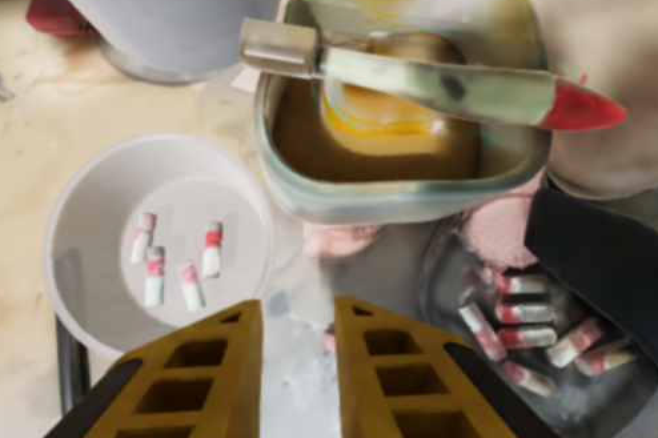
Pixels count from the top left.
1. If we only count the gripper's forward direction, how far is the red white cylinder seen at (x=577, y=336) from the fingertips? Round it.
About 2 cm.
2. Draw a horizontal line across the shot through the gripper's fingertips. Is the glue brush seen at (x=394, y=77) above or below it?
The glue brush seen at (x=394, y=77) appears above the gripper's fingertips in the shot.
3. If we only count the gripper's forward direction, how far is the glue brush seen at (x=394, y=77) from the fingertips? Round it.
About 5 cm.
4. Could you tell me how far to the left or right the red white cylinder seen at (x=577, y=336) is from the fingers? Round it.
About 12 cm to the right.
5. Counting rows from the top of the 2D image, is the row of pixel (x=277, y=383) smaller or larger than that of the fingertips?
The row number is larger for pixel (x=277, y=383).
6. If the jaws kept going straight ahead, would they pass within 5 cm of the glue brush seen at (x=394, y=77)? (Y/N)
N
